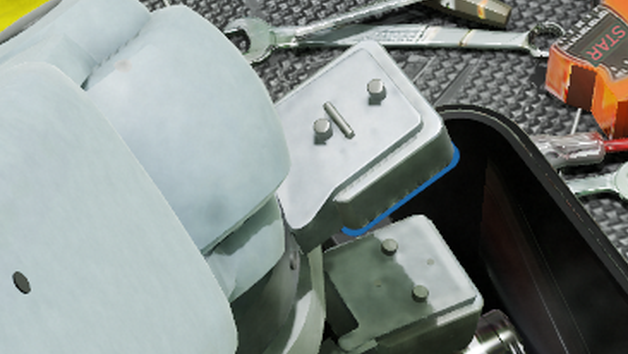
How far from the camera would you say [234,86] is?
101.6 cm

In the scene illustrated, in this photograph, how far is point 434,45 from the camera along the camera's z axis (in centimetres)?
149.8

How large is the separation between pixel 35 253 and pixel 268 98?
19.7 centimetres

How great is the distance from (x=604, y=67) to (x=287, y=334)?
0.391 metres

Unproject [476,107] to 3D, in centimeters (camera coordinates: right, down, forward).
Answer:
(6.0, -2.6, 135.2)

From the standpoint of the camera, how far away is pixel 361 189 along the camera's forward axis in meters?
1.094

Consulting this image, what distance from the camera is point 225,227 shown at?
100.8 cm

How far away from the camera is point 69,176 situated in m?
0.897

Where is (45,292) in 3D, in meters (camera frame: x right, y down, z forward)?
(-0.062, 0.027, 0.845)

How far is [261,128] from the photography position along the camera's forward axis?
1020mm

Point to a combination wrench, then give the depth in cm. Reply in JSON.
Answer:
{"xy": [392, 35], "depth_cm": 150.0}

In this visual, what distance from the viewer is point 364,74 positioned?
1.104 m

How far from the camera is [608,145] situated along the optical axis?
1.469 m

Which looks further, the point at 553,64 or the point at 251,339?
the point at 553,64

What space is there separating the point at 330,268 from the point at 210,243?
179 millimetres

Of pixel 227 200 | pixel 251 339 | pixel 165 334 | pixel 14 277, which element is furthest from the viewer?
pixel 251 339

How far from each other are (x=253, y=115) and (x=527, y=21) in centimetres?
50.2

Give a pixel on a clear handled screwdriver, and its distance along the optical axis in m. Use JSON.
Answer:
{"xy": [561, 152], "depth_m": 1.465}
